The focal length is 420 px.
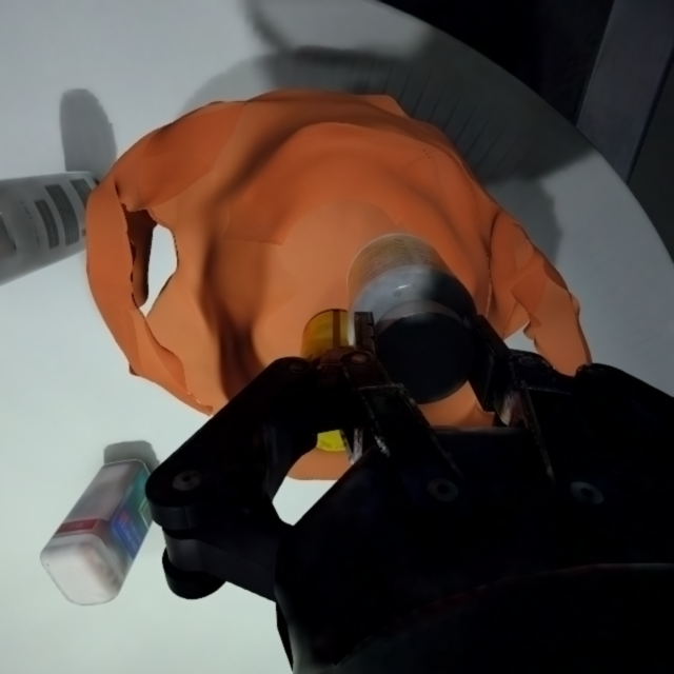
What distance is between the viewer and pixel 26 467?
0.375 meters

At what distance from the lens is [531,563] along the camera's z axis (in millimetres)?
68

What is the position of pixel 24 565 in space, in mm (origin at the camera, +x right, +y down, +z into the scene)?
(-321, 235, 430)

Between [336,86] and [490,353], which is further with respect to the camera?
[336,86]

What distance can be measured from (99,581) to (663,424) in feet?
1.150

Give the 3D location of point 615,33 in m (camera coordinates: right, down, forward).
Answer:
(0.752, -0.820, 1.128)

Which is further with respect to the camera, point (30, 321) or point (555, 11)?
point (555, 11)

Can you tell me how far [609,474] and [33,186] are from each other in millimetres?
266

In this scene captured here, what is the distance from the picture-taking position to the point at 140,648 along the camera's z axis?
490 millimetres

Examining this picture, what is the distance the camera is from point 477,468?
0.088 m

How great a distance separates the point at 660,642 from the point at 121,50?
1.054 ft

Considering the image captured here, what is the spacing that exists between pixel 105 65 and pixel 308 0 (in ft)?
0.407

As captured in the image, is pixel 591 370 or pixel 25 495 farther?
pixel 25 495

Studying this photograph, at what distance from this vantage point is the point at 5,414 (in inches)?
13.81

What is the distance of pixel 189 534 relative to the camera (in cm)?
7.9

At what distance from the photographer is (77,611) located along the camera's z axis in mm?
461

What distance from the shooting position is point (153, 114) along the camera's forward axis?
0.842 ft
